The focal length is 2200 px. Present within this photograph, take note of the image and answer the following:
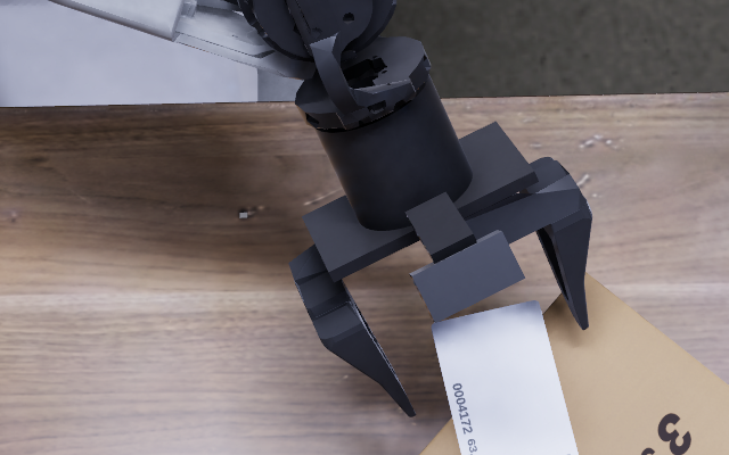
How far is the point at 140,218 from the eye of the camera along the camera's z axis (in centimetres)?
119.2

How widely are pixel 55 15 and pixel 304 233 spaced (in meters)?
0.45

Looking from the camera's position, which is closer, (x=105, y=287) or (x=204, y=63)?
(x=105, y=287)

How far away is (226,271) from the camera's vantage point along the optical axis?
1180mm

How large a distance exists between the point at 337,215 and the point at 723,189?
0.858ft

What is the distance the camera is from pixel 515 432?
3.452 ft

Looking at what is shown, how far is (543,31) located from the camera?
7.103 ft

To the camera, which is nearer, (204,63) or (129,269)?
(129,269)

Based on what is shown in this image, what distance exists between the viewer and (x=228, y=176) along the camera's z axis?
47.16 inches

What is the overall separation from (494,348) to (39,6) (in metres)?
0.61

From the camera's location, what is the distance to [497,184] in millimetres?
983

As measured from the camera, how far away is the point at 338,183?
1.19 meters

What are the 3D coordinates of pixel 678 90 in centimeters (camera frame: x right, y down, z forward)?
(30.5, -13.3, 213.8)

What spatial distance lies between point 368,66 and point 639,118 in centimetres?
25.4

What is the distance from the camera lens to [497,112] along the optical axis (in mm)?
1203

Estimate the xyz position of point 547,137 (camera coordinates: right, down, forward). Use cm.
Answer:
(9.9, -4.9, 119.7)
